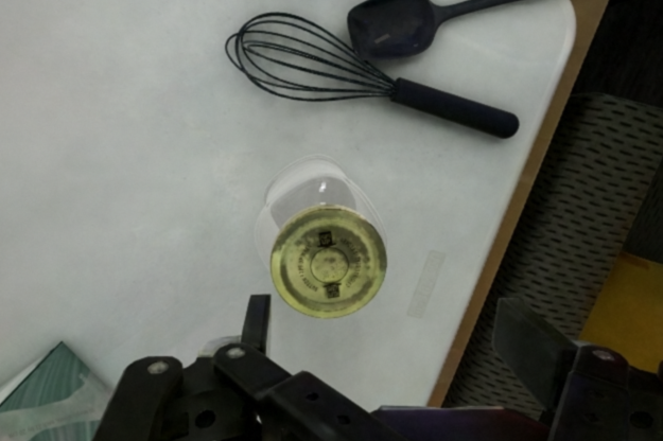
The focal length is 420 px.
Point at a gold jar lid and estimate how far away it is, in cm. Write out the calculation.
Location: (308, 275)
Edges: (270, 261), (386, 261)
Size in the image = 386 - 270 = 116 px
Actual size ≈ 6.5 cm
Depth = focal length · actual size / size in the image = 420 · 6.5 / 116 = 23.5 cm
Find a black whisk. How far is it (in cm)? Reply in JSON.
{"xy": [407, 94], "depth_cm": 35.4}
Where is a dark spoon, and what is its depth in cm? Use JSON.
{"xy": [376, 19], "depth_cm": 35.2}
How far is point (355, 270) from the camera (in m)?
0.234
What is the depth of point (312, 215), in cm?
22.4
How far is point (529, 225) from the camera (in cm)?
49.2
